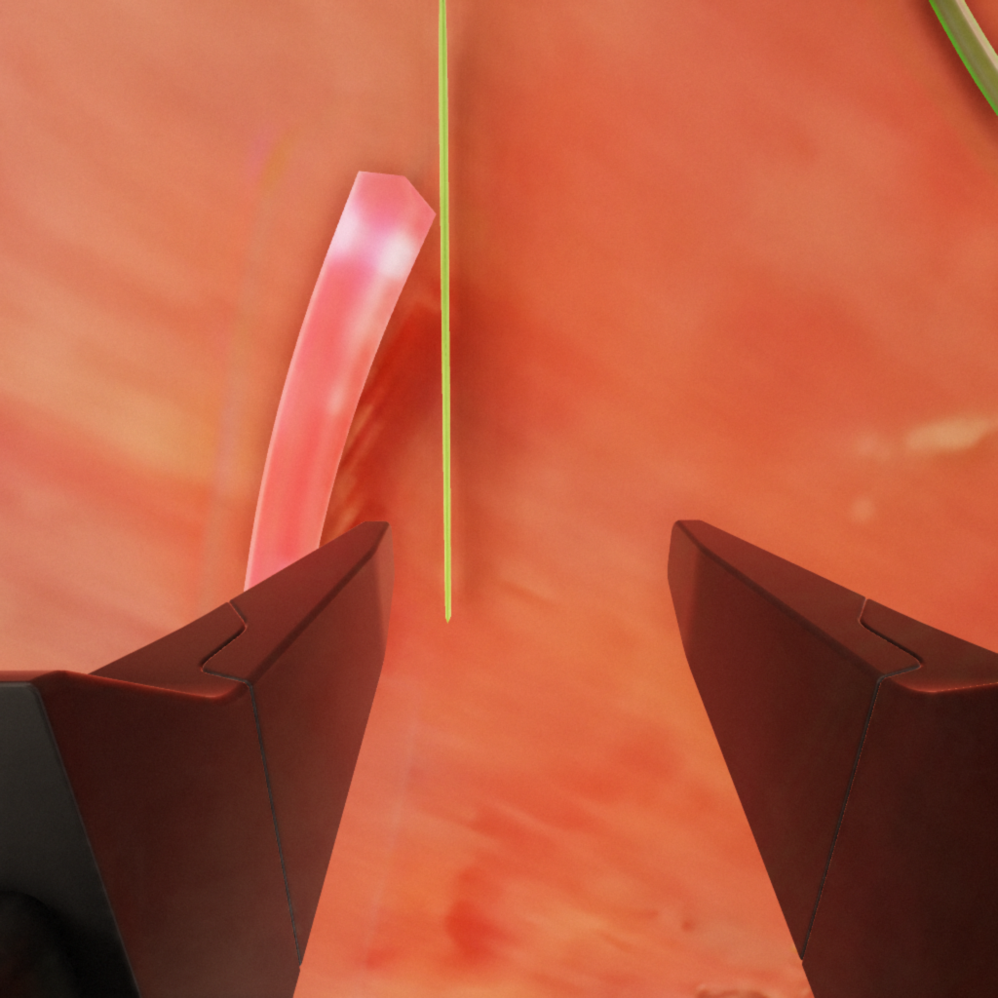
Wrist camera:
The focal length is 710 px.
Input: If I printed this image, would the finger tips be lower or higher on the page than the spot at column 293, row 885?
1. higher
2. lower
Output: 1
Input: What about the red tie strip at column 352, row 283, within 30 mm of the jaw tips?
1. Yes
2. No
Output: 2
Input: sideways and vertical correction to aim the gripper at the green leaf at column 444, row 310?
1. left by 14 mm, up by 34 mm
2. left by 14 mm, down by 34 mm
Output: 1
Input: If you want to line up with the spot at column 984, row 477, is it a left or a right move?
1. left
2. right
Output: 2
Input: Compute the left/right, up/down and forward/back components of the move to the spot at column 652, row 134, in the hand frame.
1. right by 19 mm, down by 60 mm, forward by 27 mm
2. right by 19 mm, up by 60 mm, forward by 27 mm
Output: 2
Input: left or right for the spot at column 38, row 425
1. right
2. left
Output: 2
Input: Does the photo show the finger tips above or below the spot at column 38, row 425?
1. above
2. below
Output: 2
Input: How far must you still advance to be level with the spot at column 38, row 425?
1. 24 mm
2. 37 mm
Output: 1
